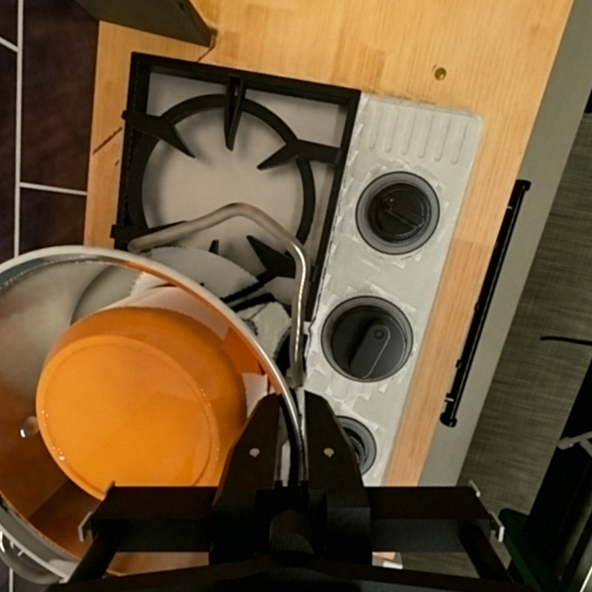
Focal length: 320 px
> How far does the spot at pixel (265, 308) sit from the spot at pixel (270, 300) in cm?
1.1
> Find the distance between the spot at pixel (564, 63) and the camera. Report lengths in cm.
24.7
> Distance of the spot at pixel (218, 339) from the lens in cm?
12.5
